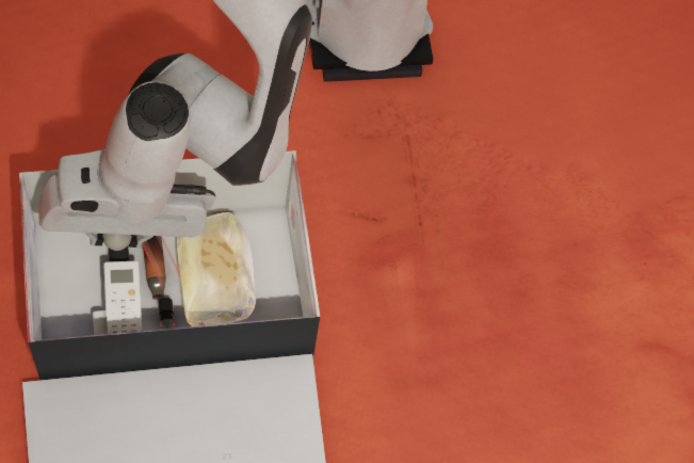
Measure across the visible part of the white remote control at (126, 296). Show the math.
Physical size ≈ 4.3 cm
Opposite edges: (105, 297), (140, 296)
Apparent size = sqrt((140 - 105)^2 + (297 - 296)^2) = 35 px
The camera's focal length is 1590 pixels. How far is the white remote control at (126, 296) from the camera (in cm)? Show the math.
Depth = focal length * physical size / apparent size = 1590 * 4.3 / 35 = 195.3 cm
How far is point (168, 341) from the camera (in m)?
1.922
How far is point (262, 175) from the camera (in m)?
1.855
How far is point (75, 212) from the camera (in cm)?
190.2
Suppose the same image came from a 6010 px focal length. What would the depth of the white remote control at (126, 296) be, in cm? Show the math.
Depth = focal length * physical size / apparent size = 6010 * 4.3 / 35 = 738.4 cm
